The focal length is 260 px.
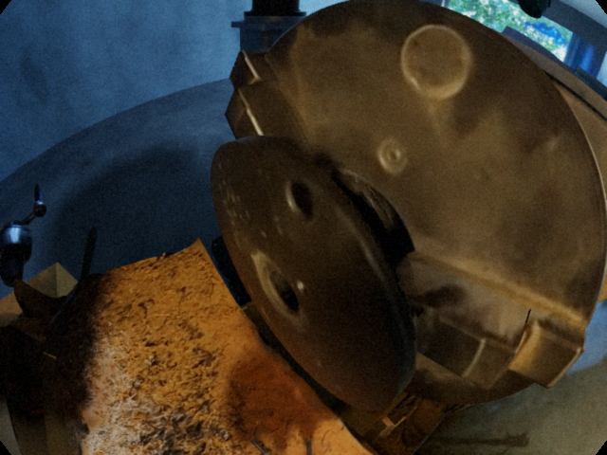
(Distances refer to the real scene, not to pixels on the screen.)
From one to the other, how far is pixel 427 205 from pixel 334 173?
0.046 meters

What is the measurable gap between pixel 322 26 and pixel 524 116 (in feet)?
0.255

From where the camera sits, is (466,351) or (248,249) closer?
(466,351)

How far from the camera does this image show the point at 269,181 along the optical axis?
0.070 m

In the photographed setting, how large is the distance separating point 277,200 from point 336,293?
0.030m

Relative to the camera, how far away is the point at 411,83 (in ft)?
0.214

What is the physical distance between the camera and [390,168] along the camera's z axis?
87 millimetres

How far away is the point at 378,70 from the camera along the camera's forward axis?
7.1 cm

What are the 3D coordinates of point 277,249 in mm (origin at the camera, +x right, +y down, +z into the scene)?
(-9, 8, 87)

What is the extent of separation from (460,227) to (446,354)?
0.044m

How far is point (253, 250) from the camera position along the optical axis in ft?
0.367

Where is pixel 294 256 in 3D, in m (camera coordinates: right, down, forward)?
(-0.003, 0.009, 0.077)

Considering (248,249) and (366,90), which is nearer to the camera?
(366,90)

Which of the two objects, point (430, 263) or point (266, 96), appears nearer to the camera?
point (430, 263)

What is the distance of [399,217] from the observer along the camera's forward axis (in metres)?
0.094

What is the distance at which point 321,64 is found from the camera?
0.089 m

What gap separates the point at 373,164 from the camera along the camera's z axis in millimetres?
93
